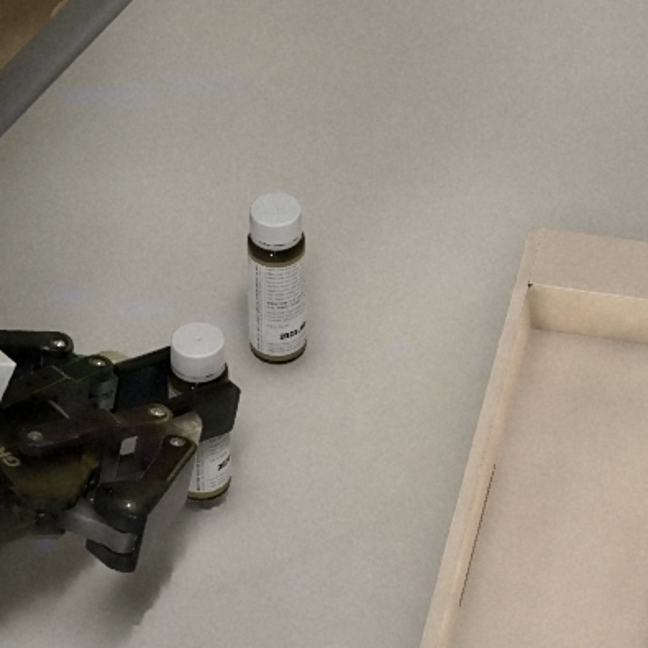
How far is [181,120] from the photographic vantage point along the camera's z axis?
64.45 inches

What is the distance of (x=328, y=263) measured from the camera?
1.567 metres

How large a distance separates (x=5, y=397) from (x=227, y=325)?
190mm

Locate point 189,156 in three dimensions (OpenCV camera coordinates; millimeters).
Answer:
(-60, -75, 1619)

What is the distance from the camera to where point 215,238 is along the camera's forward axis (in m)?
1.579

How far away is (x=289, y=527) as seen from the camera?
1453 mm

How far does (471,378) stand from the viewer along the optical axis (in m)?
1.515

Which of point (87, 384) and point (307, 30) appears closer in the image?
point (87, 384)

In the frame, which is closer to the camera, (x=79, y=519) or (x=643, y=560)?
(x=79, y=519)

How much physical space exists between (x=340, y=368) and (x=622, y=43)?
251mm

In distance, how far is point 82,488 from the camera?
1350mm

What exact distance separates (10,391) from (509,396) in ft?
0.755

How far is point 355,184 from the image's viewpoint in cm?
160.4

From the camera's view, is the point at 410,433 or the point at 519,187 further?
the point at 519,187

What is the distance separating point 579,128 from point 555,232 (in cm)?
10.5

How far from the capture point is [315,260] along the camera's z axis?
61.76 inches

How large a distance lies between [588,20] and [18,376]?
0.394 metres

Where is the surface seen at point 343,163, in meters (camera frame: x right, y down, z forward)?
(0.009, -0.071, 1.615)

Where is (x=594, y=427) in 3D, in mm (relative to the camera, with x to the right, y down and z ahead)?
(111, 42, 1491)

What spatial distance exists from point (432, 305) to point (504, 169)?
0.310 ft

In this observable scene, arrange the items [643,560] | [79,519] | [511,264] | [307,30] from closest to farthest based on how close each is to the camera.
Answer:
[79,519]
[643,560]
[511,264]
[307,30]

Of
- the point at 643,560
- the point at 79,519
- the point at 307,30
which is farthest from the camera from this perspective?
the point at 307,30

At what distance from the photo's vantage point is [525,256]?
60.22 inches
